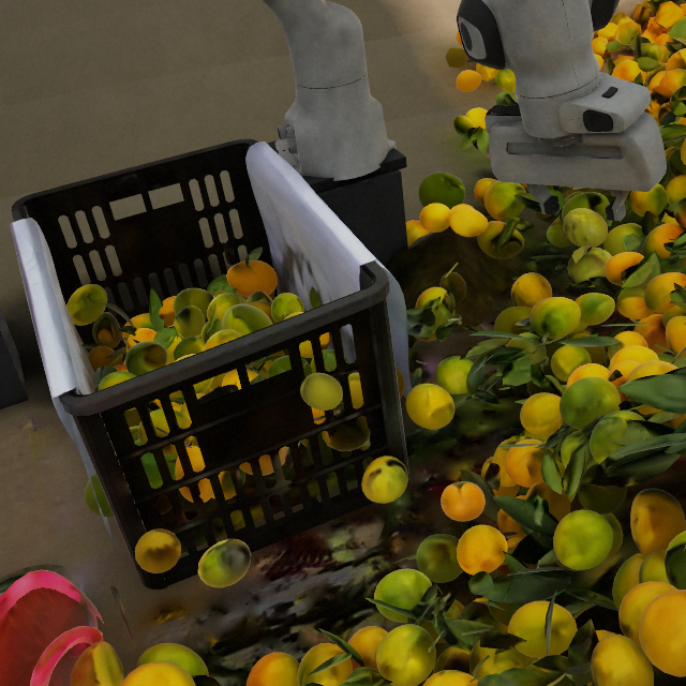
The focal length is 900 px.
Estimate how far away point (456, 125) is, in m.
1.876
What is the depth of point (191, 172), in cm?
128.6
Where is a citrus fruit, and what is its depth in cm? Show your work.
Pixel: (602, 308)
Endpoints: (594, 292), (594, 324)
Apparent span = 324 - 292 = 32 px
Real span ≈ 3.9 cm
Distance from the camera = focal length · real span / apparent span = 900 · 3.9 / 32 = 109.7 cm
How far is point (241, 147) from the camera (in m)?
1.296
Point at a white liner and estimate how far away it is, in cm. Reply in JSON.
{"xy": [32, 243], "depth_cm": 111.0}
